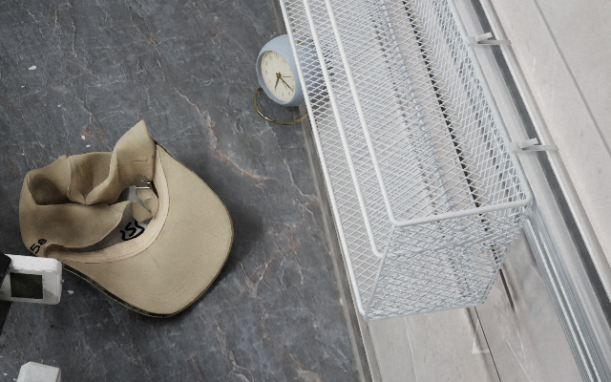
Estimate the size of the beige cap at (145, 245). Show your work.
Physical size ≈ 21.7 cm
Edge pixels: (59, 157), (198, 298)
Size in pixels = √((198 - 59)² + (298 - 157)²) = 198 px
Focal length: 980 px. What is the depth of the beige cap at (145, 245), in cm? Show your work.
Depth = focal length · physical size / size in pixels = 980 · 21.7 / 198 = 107.4 cm
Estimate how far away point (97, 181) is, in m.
1.095
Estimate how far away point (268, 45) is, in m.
1.194
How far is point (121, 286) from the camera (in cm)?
101.6
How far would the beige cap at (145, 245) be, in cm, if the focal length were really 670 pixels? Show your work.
Depth = focal length · physical size / size in pixels = 670 · 21.7 / 198 = 73.4 cm
